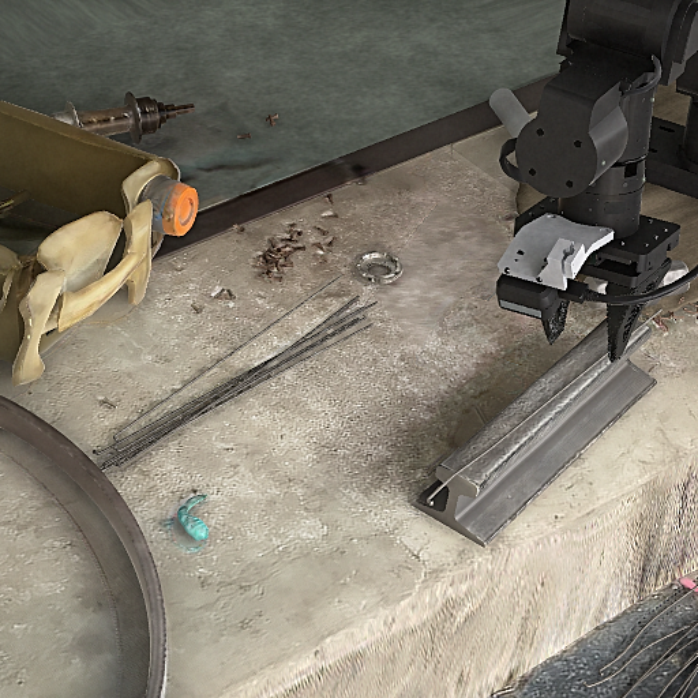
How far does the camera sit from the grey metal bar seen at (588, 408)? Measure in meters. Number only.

1.46

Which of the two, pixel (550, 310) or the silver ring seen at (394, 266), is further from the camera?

silver ring seen at (394, 266)

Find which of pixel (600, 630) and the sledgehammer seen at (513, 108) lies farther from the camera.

sledgehammer seen at (513, 108)

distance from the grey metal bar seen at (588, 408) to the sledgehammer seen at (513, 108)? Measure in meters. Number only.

0.38

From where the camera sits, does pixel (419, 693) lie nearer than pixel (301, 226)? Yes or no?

yes

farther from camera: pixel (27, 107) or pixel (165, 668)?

pixel (27, 107)

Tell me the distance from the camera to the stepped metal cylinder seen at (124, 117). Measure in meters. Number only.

1.69

